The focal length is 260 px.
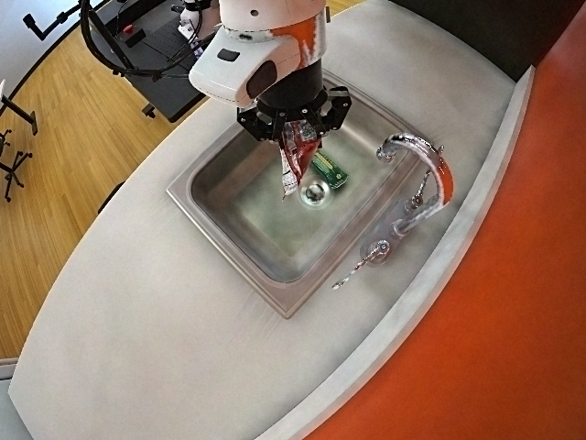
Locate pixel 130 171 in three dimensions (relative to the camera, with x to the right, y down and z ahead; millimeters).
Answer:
(-1136, -336, 1513)

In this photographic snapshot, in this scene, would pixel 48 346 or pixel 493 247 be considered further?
pixel 48 346

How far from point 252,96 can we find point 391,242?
0.34 meters

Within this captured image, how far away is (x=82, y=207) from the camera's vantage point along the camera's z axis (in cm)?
147.8

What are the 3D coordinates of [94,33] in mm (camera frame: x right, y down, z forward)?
(-1078, -1013, 816)

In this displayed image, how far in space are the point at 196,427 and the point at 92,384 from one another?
297mm

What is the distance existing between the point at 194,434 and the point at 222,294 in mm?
320

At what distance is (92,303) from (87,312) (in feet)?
0.10

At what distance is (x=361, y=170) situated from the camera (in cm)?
60.1

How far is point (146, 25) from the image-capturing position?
75.7 cm

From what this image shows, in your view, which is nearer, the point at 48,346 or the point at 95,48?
the point at 95,48

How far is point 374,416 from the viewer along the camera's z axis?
0.687 ft

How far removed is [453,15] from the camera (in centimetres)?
53.1

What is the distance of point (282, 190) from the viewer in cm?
60.0

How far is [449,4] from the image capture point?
1.665ft

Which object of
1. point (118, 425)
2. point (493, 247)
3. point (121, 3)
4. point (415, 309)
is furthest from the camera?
point (121, 3)

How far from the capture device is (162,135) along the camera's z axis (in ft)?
5.14
